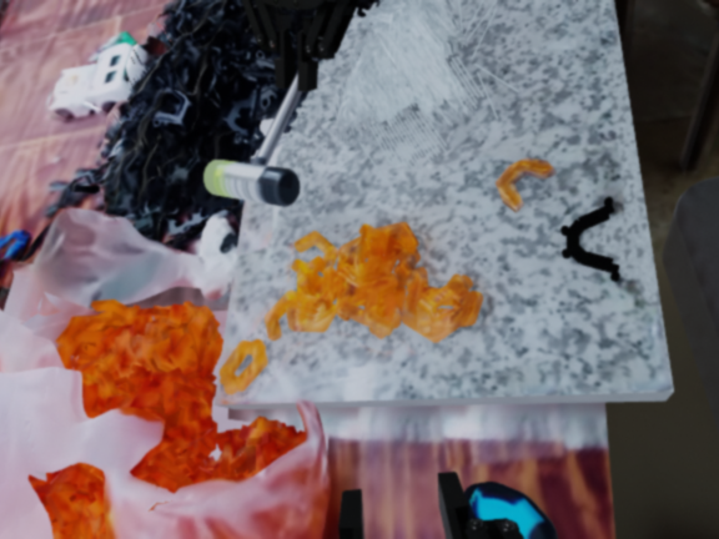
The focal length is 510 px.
Find the distance between the speckled slab located at (568, 332) and the camera.
about 293mm
how far is it the stool located at (698, 147) to the speckled slab located at (568, 332)
about 862mm
Tell me the distance between the point at (466, 129) and the point at (473, 206).
about 67mm
How far does the point at (307, 39) sit from the point at (230, 202)?
about 179mm
